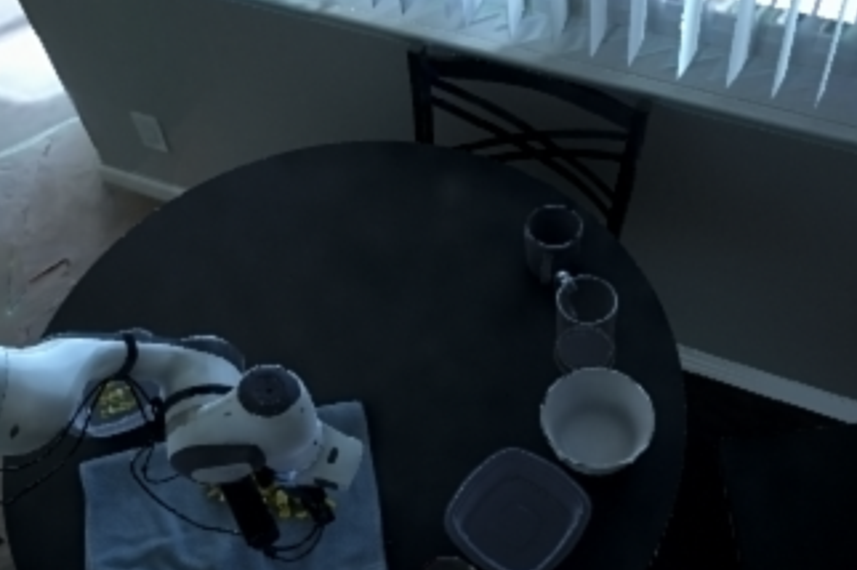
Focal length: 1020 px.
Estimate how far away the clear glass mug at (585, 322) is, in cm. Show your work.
Physical span ≈ 8.3 cm
Opposite edges: (556, 322), (614, 322)
Span in the image = 614 − 556 = 58 px
Distance = focal length × physical span / span in the image = 1020 × 8.3 / 58 = 146.0 cm
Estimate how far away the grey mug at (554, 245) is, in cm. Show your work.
Physical span ≈ 8.2 cm
Opposite edges: (527, 245), (580, 245)
Span in the image = 580 − 527 = 53 px
Distance = focal length × physical span / span in the image = 1020 × 8.2 / 53 = 157.8 cm
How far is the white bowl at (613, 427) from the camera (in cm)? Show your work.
Physical span ≈ 15.5 cm
Opposite edges: (558, 380), (636, 458)
Span in the image = √((636 − 558)² + (458 − 380)²) = 110 px
Distance = focal length × physical span / span in the image = 1020 × 15.5 / 110 = 143.7 cm
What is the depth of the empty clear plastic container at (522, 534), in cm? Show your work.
Physical span ≈ 18.1 cm
Opposite edges: (471, 561), (564, 468)
Span in the image = √((564 − 471)² + (561 − 468)²) = 132 px
Distance = focal length × physical span / span in the image = 1020 × 18.1 / 132 = 139.9 cm
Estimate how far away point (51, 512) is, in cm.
150.1
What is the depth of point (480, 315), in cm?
164.7
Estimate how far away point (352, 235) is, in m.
1.765
